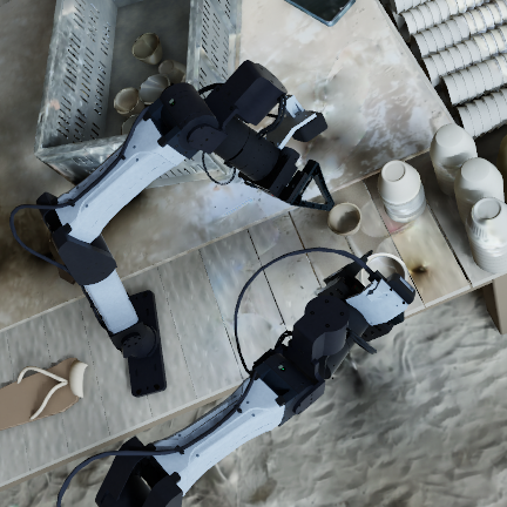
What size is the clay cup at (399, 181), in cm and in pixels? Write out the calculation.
Actual span ≈ 7.0 cm
Opposite edges: (399, 161), (399, 203)
Apparent span = 203 - 161 = 42 px
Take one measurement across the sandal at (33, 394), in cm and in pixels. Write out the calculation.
Actual span ≈ 10.7 cm
Opposite edges: (25, 366), (40, 418)
Apparent span = √((40 - 25)² + (418 - 366)²) = 54 px
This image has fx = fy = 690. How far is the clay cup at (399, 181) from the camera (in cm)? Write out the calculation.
Distance from the camera = focal length × actual span / apparent span = 690 × 7.0 / 42 = 115.0 cm
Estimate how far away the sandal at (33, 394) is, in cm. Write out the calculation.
Distance from the camera = focal length × actual span / apparent span = 690 × 10.7 / 54 = 136.7 cm
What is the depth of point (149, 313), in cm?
132.5
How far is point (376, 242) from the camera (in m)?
1.20
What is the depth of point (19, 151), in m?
1.63
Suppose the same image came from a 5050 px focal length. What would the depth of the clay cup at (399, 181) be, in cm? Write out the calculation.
Distance from the camera = focal length × actual span / apparent span = 5050 × 7.0 / 42 = 841.7 cm
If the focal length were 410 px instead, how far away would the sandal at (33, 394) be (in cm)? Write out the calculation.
Distance from the camera = focal length × actual span / apparent span = 410 × 10.7 / 54 = 81.2 cm
